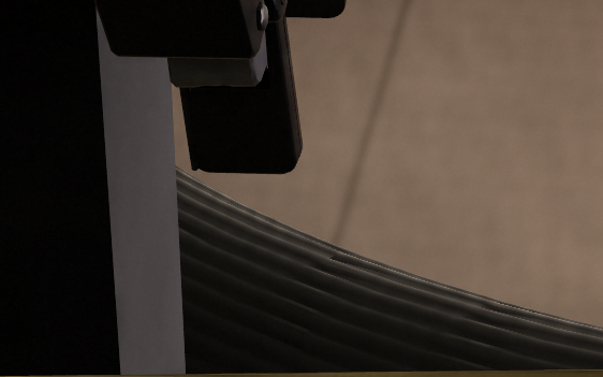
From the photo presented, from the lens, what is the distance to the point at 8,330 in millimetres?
1312

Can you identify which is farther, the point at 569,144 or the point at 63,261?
the point at 569,144

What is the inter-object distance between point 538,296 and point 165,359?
0.87m

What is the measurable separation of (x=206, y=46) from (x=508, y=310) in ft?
4.66

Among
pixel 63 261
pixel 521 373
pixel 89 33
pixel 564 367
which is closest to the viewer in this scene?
pixel 521 373

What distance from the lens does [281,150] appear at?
1.856 ft

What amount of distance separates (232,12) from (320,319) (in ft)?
4.55

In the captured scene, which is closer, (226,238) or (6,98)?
(6,98)

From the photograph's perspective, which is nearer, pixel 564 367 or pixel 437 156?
pixel 564 367

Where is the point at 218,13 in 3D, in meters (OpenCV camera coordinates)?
(-0.015, -0.031, 0.512)

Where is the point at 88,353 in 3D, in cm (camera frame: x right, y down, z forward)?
(-9.6, 7.5, 131.1)

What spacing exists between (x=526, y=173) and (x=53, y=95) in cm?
117.7

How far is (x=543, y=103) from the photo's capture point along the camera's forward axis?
2436 mm

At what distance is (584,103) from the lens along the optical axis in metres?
2.44

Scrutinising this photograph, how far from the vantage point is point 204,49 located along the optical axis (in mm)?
520

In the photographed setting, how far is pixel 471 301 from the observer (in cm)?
193.4

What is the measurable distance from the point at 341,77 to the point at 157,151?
113.7 cm

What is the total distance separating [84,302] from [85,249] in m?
0.03

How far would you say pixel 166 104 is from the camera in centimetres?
134.7

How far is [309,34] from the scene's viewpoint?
251.8cm

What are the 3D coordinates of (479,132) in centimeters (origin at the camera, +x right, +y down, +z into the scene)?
(14.7, -4.6, 240.6)

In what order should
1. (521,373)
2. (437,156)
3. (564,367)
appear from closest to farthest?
(521,373) < (564,367) < (437,156)

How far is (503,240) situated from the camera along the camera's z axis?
2296 mm
